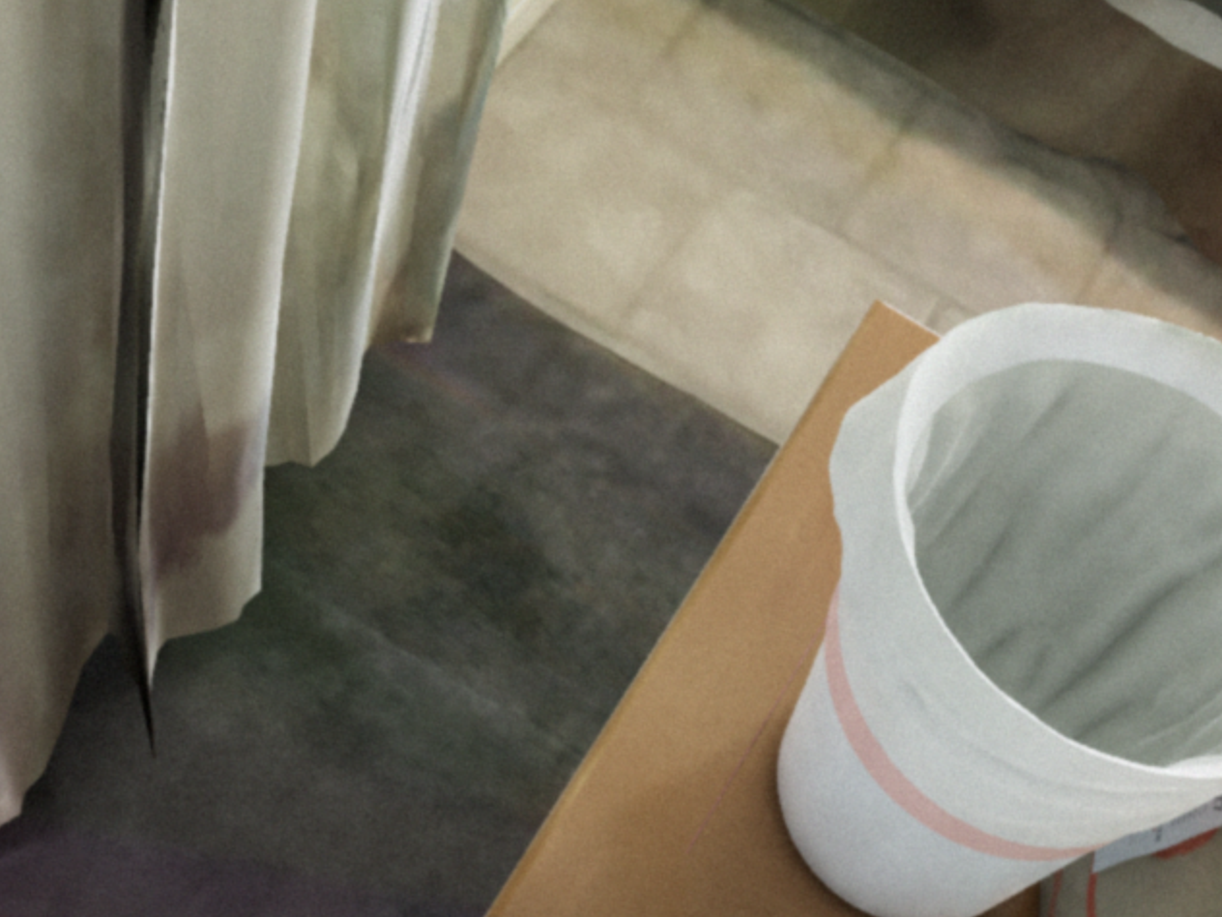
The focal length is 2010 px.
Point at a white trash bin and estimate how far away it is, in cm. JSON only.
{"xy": [1074, 587], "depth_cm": 110.2}
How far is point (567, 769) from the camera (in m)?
2.05
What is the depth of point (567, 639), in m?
2.13
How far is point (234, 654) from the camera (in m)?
2.02
